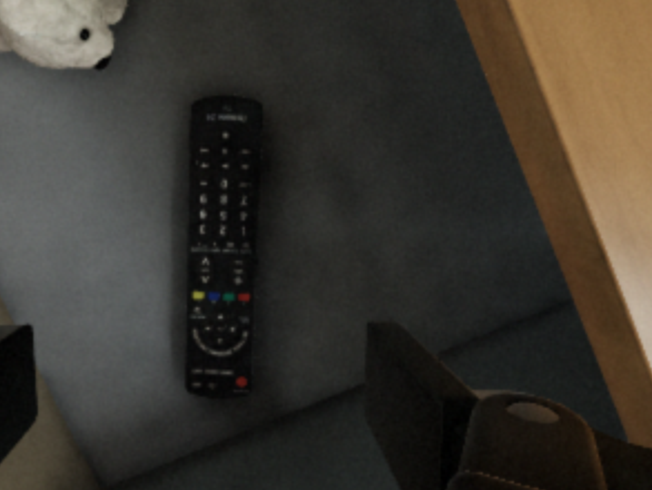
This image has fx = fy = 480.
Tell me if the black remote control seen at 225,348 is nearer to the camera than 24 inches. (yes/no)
yes
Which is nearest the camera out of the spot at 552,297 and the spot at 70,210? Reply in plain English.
The spot at 70,210, I think.
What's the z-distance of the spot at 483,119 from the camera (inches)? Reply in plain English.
The spot at 483,119 sits about 14 inches away.
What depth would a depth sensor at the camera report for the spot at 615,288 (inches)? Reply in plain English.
About 5 inches from the camera.
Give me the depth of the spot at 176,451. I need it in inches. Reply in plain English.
14 inches.
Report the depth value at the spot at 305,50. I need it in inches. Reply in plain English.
It's 13 inches away.
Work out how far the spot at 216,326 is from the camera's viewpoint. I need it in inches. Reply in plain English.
About 13 inches from the camera.
